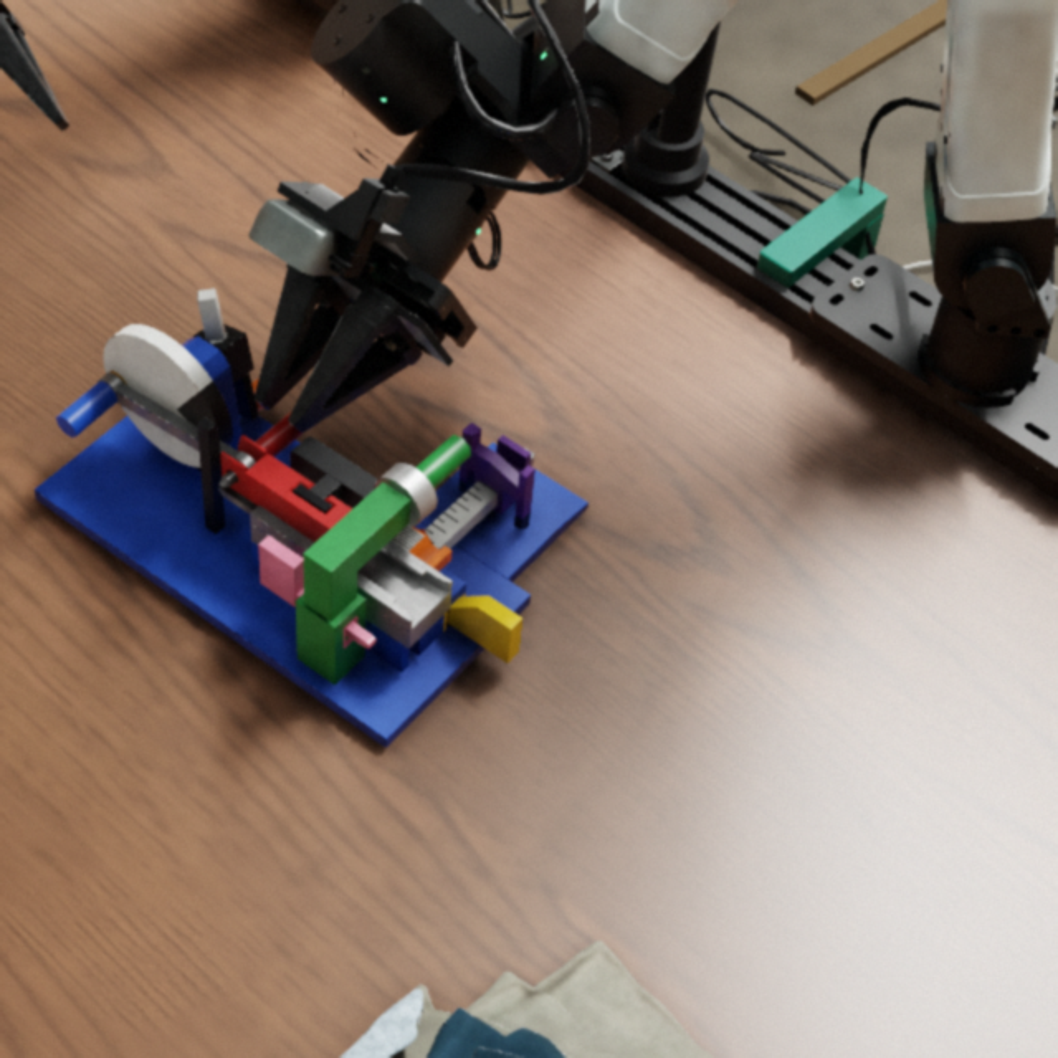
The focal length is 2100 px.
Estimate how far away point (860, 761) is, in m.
1.081
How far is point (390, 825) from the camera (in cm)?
103.8
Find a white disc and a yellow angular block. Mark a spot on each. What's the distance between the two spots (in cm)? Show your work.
White disc: pixel (147, 352), depth: about 108.9 cm
Yellow angular block: pixel (506, 625), depth: about 106.4 cm
Gap across the image: about 23.4 cm
Depth gap = 108.9 - 106.4 = 2.5 cm
Total distance = sqrt(gap across the image^2 + depth gap^2) = sqrt(23.4^2 + 2.5^2) = 23.5 cm
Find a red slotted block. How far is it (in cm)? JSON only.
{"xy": [273, 486], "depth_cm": 106.9}
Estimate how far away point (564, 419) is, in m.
1.215
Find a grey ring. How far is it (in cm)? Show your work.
Position in the image: (425, 493)
Opposite edges: (388, 469), (427, 514)
Size in pixels = sqrt((427 - 388)^2 + (514 - 469)^2) = 60 px
Real size: about 3.0 cm
Depth = focal length * real size / size in pixels = 2100 * 3.0 / 60 = 105.0 cm
